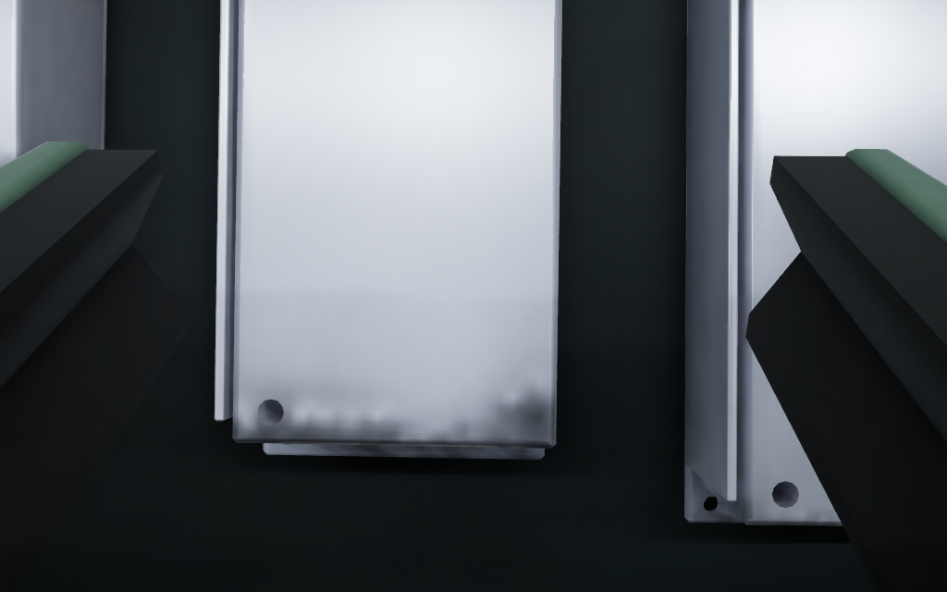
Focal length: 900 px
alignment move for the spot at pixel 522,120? Right 0.008 metres, up 0.001 metres.
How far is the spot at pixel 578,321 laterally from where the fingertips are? Right 0.020 metres.
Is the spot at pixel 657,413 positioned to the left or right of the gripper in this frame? Right.
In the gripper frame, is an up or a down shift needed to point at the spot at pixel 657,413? Down.
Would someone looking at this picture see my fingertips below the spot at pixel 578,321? No.
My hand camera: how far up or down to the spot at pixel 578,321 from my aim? Down 0.042 metres.
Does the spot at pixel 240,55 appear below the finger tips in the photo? No.
